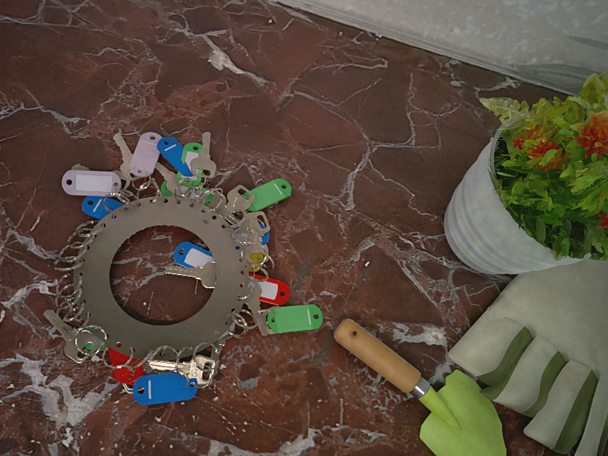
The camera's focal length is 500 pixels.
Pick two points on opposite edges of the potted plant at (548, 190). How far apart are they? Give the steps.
Real size: about 13.0 cm
Opposite edges: (548, 101), (548, 268)
Size in pixels = 268 - 101 = 167 px
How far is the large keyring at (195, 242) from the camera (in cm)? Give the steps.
Real size: about 23.0 cm
Opposite edges: (51, 322), (291, 189)
Size in pixels = sqrt((291 - 51)^2 + (322 - 189)^2) = 274 px
Depth = focal length * real size / size in pixels = 500 * 23.0 / 274 = 42.0 cm
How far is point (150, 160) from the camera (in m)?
0.455
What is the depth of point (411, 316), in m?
0.454
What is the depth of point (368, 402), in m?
0.418
